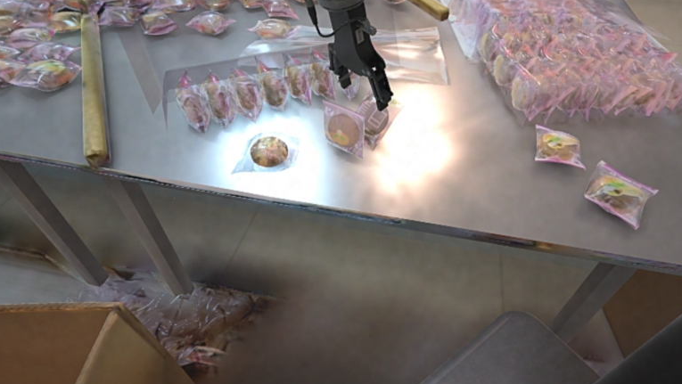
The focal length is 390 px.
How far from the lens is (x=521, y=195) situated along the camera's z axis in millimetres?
530

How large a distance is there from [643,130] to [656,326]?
515mm

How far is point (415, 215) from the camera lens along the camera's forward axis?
50.9 cm

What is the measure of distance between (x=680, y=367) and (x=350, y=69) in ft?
1.486

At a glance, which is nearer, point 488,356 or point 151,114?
point 151,114

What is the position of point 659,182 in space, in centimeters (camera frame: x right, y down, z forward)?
(47.3, -1.5, 54.4)

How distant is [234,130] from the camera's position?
63.8 centimetres

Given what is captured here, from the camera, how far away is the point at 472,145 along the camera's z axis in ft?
1.990

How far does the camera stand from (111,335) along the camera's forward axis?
1.403 ft

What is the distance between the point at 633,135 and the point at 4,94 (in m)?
1.055

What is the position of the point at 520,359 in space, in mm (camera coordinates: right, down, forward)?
(338, 313, 713)

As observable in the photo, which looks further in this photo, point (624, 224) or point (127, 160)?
point (127, 160)

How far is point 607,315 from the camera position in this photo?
3.391 feet

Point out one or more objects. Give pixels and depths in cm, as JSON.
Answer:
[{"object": "loose snack packet", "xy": [567, 149], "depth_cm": 55.4}]

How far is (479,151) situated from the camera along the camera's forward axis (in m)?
0.597

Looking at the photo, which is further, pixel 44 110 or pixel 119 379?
pixel 44 110

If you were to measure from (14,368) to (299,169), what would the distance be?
45.6 centimetres

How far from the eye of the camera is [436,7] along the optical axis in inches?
32.98
